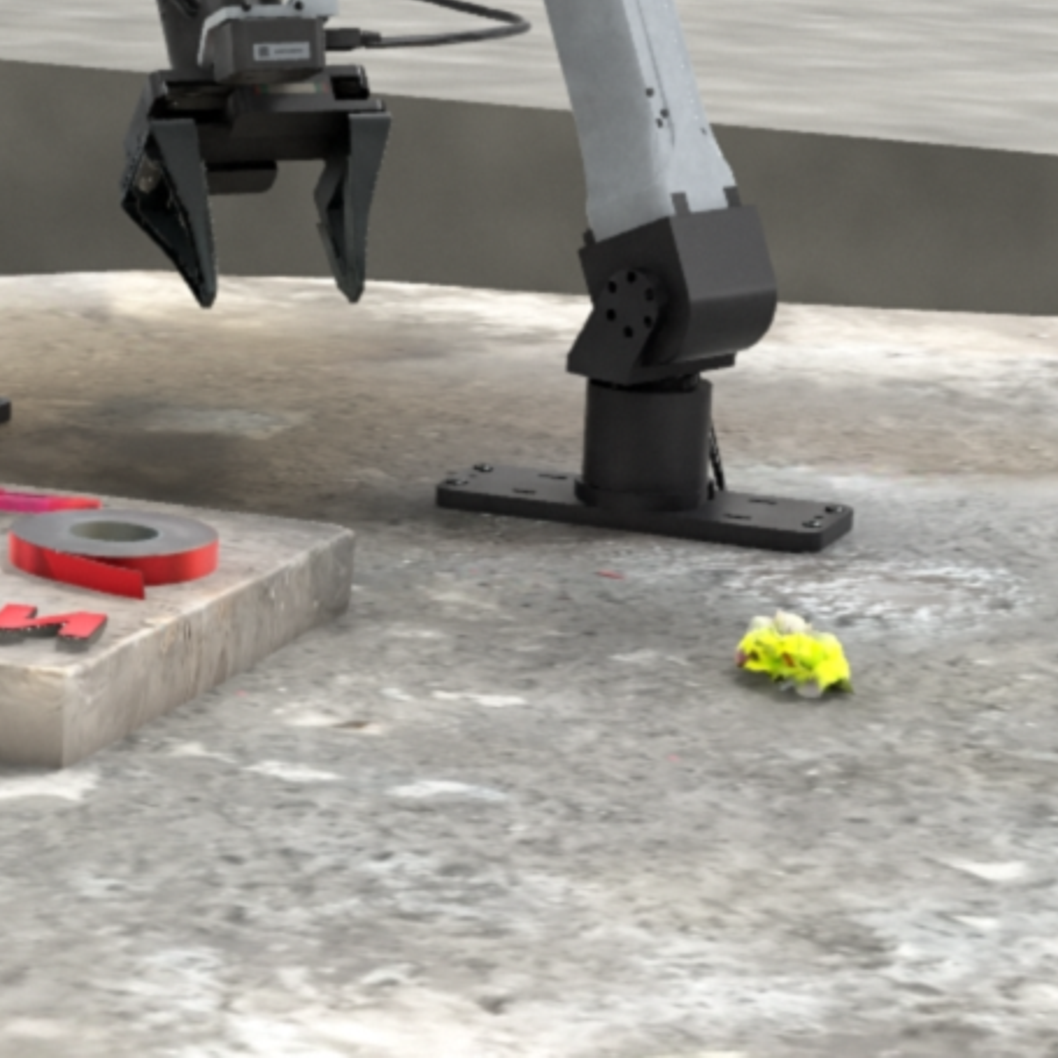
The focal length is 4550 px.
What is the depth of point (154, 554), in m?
1.906
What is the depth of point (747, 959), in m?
1.593
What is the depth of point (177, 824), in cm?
171.6
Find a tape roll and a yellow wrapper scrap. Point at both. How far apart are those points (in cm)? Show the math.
Tape roll: at (54, 549), depth ≈ 190.8 cm
Yellow wrapper scrap: at (768, 638), depth ≈ 194.8 cm
Difference in the image plane ≈ 30.5 cm
Depth difference = 194.8 - 190.8 = 4.0 cm
Straight-line distance = √(difference in the image plane² + depth difference²) = √(30.5² + 4.0²) = 30.8 cm
